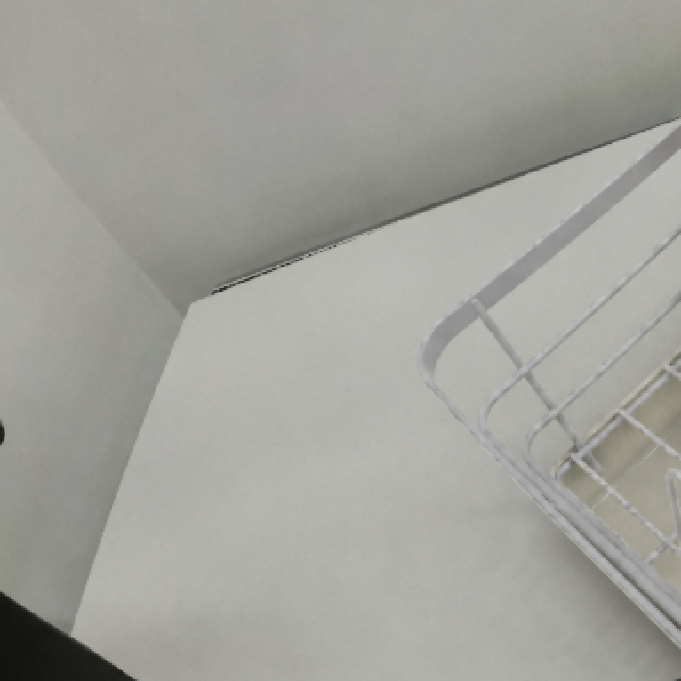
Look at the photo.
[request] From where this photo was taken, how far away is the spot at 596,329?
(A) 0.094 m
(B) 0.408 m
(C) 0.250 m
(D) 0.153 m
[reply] B
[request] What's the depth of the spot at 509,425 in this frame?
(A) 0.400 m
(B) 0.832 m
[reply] A
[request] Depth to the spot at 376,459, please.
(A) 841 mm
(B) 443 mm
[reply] B
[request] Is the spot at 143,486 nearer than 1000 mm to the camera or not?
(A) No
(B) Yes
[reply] B
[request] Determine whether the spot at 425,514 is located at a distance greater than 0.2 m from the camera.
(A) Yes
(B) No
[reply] A
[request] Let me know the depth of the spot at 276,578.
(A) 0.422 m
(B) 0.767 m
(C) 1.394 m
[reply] A
